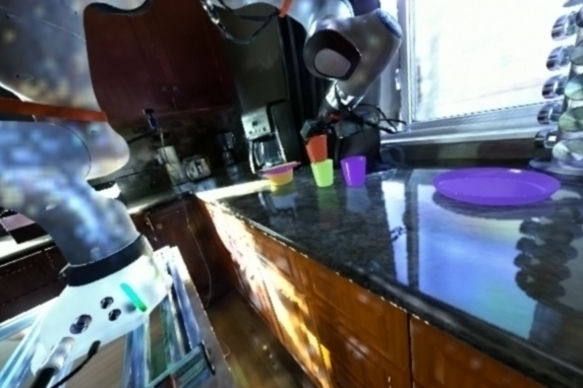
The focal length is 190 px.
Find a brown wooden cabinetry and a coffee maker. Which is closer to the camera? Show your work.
Brown wooden cabinetry: pixel (356, 350), depth ≈ 41.5 cm
Coffee maker: pixel (265, 149), depth ≈ 92.8 cm
Depths: 41.5 < 92.8
Closer: brown wooden cabinetry
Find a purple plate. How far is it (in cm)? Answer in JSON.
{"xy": [531, 190], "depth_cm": 37.4}
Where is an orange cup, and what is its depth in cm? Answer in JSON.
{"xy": [314, 147], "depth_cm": 61.5}
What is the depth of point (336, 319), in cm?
43.8
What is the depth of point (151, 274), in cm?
40.5
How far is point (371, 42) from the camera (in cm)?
34.2
